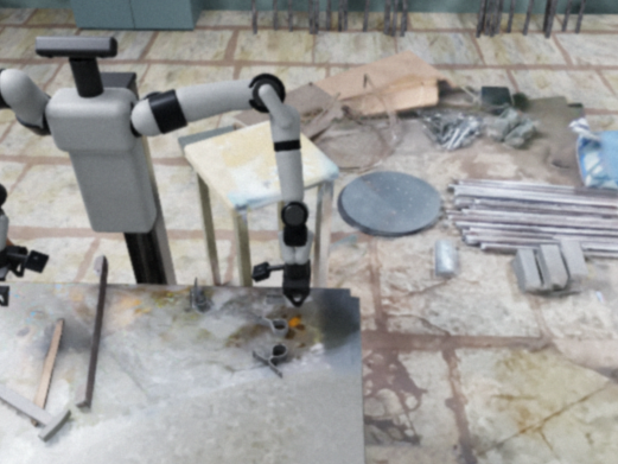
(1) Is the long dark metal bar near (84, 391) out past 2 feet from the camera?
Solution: yes
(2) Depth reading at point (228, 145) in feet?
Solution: 7.4
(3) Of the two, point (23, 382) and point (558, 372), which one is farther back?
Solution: point (558, 372)
